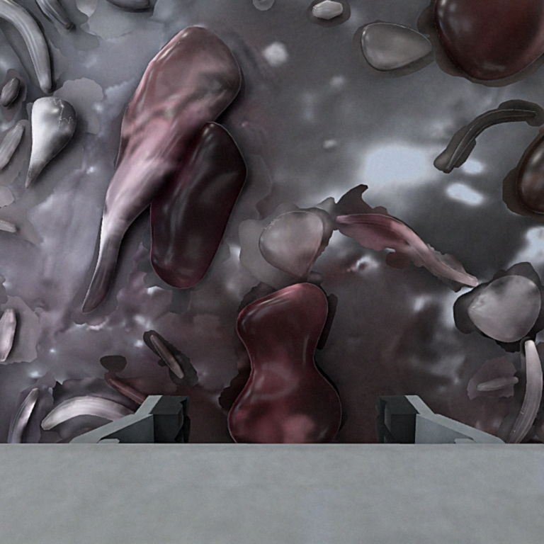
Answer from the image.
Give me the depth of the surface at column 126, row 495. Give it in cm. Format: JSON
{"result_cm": 7.1}
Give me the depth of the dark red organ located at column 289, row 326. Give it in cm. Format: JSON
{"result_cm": 16.3}
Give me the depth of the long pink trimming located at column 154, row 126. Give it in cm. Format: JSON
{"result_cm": 15.1}
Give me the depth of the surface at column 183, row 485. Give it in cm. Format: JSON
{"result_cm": 7.3}
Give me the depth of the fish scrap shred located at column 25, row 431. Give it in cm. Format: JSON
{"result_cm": 18.0}
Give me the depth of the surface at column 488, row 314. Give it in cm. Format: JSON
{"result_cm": 16.9}
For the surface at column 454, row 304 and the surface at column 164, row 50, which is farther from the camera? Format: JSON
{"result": "surface at column 454, row 304"}
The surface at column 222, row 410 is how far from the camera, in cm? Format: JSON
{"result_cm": 18.0}
